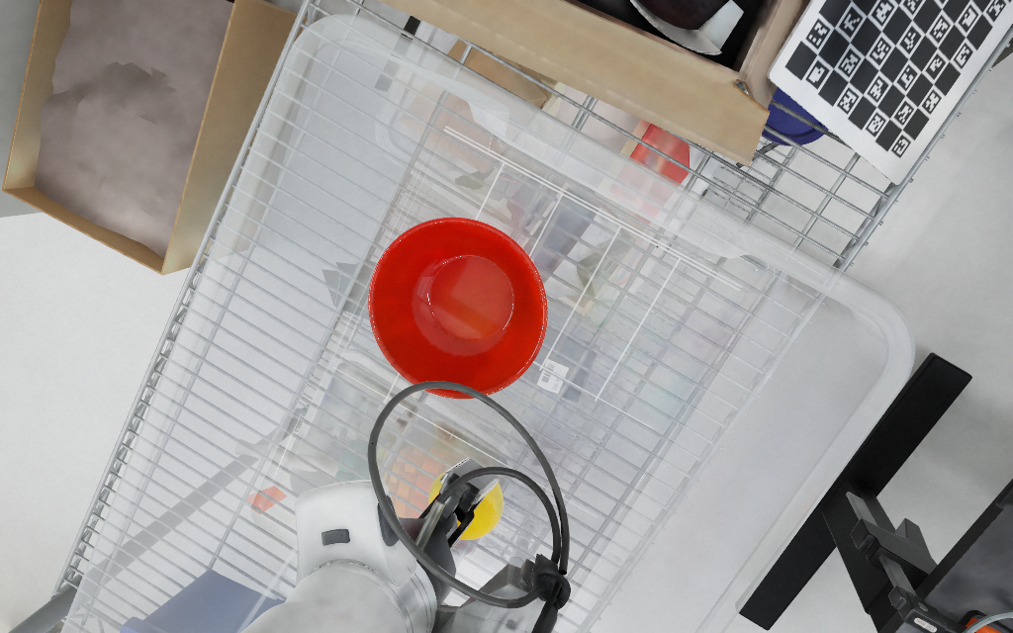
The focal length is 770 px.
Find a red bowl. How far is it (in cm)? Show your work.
Location: (450, 303)
Edges: (369, 290), (548, 317)
Apparent size = sqrt((548 - 369)^2 + (317 - 290)^2) = 181 px
Real size ≈ 15.8 cm
Distance = focal length * real size / apparent size = 770 * 15.8 / 181 = 67.2 cm
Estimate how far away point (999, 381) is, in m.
1.328
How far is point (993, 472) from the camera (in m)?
1.364
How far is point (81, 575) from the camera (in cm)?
88.6
